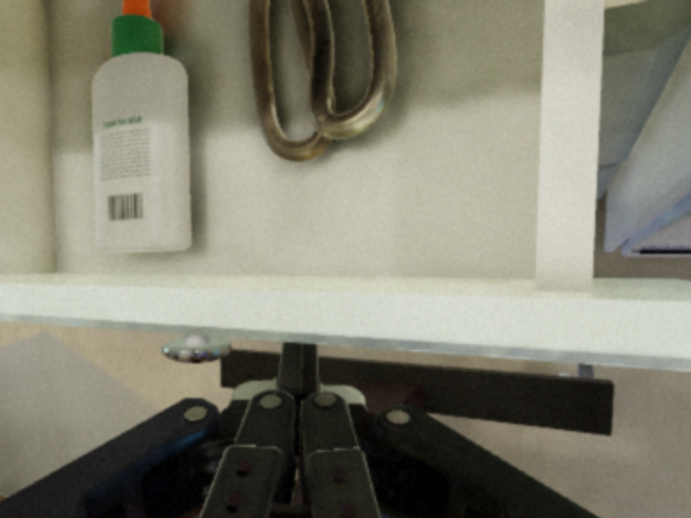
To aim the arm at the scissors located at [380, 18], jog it 0.032 m to the right and 0.104 m up.
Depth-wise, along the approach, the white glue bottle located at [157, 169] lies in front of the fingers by 0.114 m.
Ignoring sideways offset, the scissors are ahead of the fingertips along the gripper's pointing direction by 0.093 m.
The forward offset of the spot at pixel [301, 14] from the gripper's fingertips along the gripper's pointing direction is 0.119 m.
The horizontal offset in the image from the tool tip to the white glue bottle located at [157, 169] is 0.073 m to the left.
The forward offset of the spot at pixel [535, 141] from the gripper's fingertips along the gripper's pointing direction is 0.065 m.
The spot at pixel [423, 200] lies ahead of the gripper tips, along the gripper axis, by 0.075 m.
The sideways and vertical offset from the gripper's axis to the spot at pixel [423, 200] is 0.053 m to the right and 0.033 m up.
